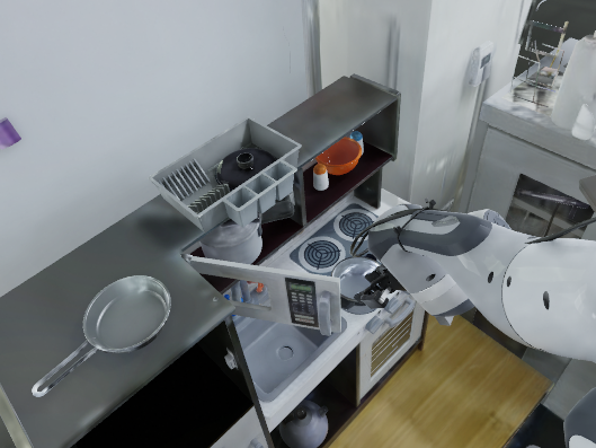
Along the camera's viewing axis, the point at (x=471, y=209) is 151.8cm out.
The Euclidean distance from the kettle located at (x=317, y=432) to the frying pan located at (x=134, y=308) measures 78.4cm.
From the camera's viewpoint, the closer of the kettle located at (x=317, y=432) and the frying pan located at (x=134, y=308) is the frying pan.
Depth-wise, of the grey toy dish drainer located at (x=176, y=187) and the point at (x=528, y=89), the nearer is the grey toy dish drainer located at (x=176, y=187).
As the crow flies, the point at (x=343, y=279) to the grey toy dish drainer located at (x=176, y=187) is 49.1cm.
